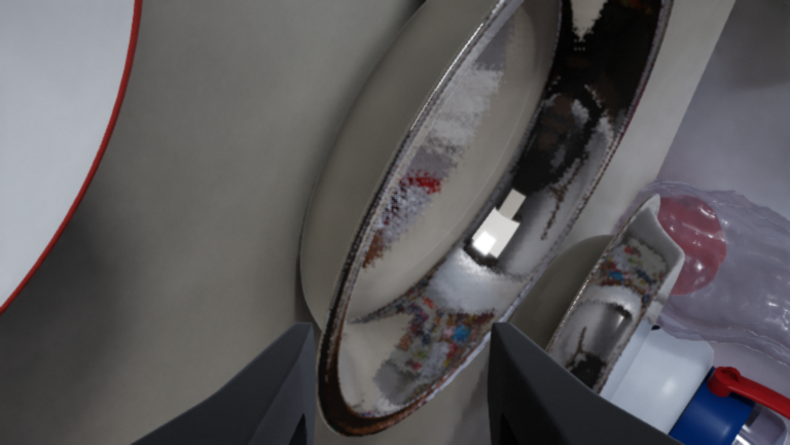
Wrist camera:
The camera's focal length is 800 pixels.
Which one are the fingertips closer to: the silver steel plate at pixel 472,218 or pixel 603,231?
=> The silver steel plate at pixel 472,218.
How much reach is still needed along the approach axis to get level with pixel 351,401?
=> 5.5 cm.
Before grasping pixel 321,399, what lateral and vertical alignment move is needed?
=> Left by 1.8 cm, down by 4.2 cm.
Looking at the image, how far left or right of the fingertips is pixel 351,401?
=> Left by 1.2 cm.
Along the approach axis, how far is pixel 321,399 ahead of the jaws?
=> 3.8 cm.
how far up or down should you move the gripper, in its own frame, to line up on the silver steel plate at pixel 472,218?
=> Down by 5.5 cm.
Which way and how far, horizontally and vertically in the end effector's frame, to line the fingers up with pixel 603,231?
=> Right by 12.8 cm, down by 16.4 cm.
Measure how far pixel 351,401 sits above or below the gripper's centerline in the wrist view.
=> Down by 5.8 cm.
